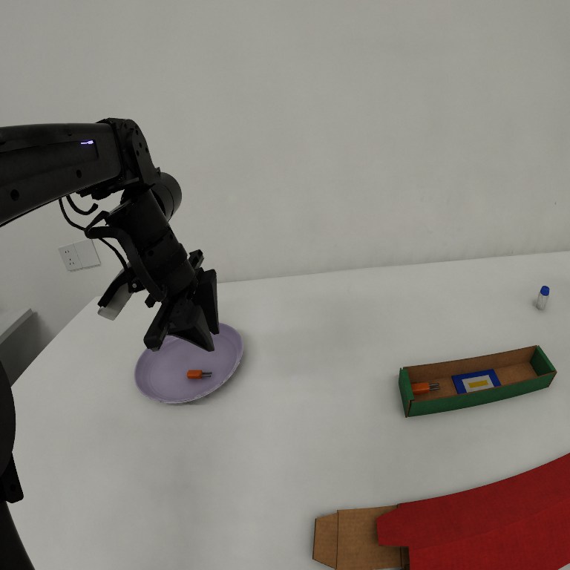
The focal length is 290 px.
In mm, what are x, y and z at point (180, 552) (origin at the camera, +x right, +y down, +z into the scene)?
(-108, 276, 190)

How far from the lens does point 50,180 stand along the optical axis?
0.369ft

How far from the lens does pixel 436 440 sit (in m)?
0.268

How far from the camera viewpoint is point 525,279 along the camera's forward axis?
0.497 meters

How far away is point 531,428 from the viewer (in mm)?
231

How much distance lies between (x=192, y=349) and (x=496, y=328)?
0.543m

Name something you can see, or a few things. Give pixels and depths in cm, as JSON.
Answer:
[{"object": "tray", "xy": [518, 372], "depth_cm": 30.7}]

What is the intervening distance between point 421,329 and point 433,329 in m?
0.021

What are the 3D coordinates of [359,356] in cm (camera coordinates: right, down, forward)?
(11.4, 11.0, 42.1)

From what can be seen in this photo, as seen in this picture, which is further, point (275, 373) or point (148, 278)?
point (275, 373)

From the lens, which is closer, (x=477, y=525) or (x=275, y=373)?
(x=477, y=525)

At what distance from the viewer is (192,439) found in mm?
329

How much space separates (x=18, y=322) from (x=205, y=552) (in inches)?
45.00

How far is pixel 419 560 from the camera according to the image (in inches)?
5.49

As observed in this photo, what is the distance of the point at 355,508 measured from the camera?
222 millimetres

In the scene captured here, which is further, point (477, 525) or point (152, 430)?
point (152, 430)

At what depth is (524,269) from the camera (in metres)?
0.531

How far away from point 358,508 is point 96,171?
372 millimetres
